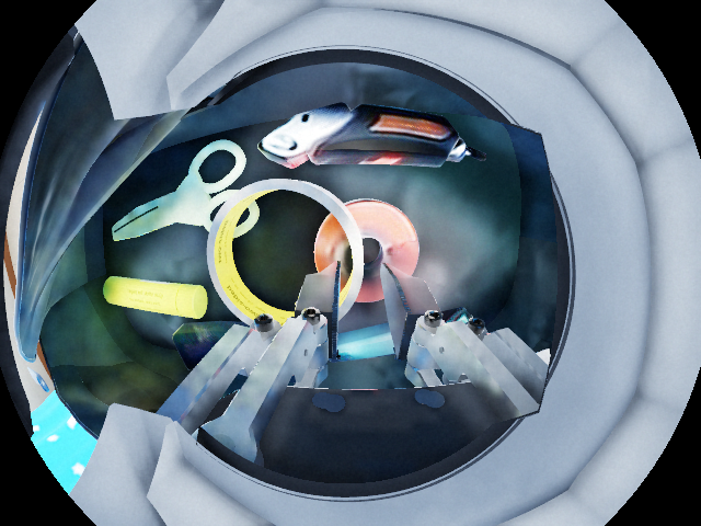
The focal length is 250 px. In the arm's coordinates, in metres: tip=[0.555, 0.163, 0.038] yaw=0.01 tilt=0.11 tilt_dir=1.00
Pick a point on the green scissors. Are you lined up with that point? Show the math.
Green scissors: pixel (196, 199)
Where the gripper would land: (355, 255)
Gap right in the image: about -0.110 m
Gap up in the image: about 0.036 m
Image right, in the arm's axes = (cos(yaw), sin(yaw)) = (cos(0.01), sin(0.01)) = (1.000, 0.010)
Image up, in the arm's axes = (-sin(yaw), cos(yaw)) = (-0.010, 1.000)
Move = gap right * image right + gap up * image up = -0.110 * (1.000, 0.010) + 0.036 * (-0.010, 1.000) = (-0.110, 0.035) m
Goal = tip + move = (0.555, 0.163) + (-0.110, 0.035) = (0.445, 0.198) m
Length of the move = sqrt((-0.110)^2 + 0.035^2) = 0.115 m
Lined up (within 0.02 m)? 0.115 >= 0.02, so no
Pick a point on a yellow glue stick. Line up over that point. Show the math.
Yellow glue stick: pixel (194, 299)
Where the gripper would land: (355, 255)
Gap right in the image: about -0.112 m
Gap up in the image: about -0.032 m
Image right, in the arm's axes = (cos(yaw), sin(yaw)) = (cos(0.01), sin(0.01)) = (1.000, 0.010)
Image up, in the arm's axes = (-sin(yaw), cos(yaw)) = (-0.010, 1.000)
Move = gap right * image right + gap up * image up = -0.112 * (1.000, 0.010) + (-0.032) * (-0.010, 1.000) = (-0.112, -0.033) m
Goal = tip + move = (0.555, 0.163) + (-0.112, -0.033) = (0.443, 0.130) m
Length of the move = sqrt((-0.112)^2 + (-0.033)^2) = 0.117 m
Lined up before the move (within 0.02 m)? 0.117 >= 0.02, so no
